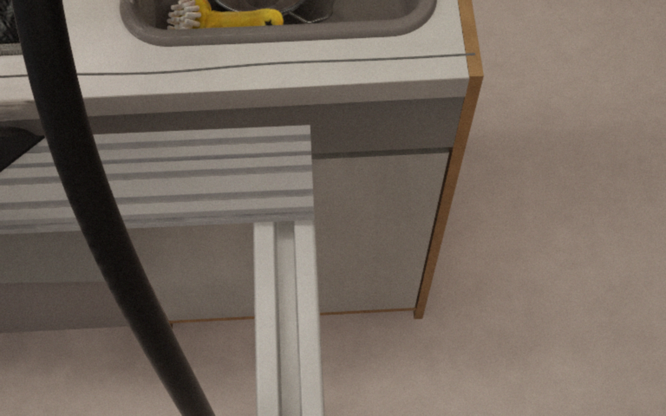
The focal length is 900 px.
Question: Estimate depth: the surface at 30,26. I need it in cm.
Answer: About 21.2 centimetres.

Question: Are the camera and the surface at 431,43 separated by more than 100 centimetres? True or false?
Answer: False.

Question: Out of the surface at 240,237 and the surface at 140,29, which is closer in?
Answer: The surface at 140,29.

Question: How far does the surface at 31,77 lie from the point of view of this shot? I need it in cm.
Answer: About 21.8 centimetres.

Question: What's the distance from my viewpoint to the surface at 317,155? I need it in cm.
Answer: About 76.5 centimetres.

